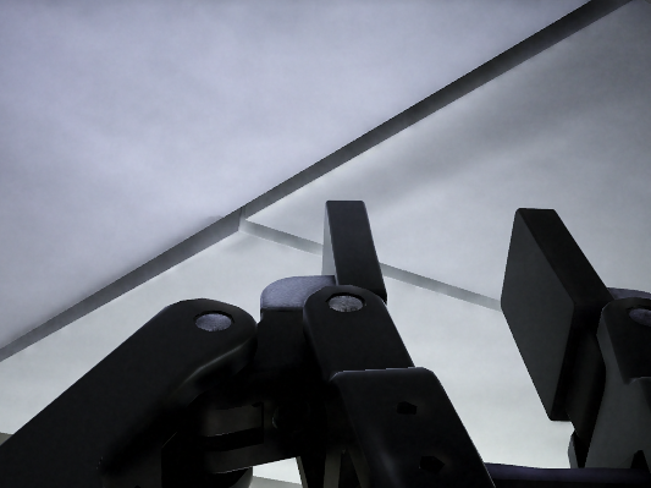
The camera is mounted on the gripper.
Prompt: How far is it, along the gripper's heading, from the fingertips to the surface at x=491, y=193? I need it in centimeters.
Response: 7.5 cm

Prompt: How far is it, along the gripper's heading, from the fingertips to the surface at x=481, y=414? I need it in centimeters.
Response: 26.1 cm

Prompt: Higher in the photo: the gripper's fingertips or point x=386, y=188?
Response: Point x=386, y=188

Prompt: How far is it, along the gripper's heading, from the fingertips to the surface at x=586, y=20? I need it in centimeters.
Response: 2.2 cm

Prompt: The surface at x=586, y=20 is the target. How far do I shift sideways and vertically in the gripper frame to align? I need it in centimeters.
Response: Right: 2.9 cm, up: 3.8 cm

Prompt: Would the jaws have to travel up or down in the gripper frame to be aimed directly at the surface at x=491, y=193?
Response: Down

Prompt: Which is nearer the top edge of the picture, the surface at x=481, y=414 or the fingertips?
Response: The fingertips

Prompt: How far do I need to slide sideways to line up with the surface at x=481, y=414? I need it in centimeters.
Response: Right: 8.6 cm

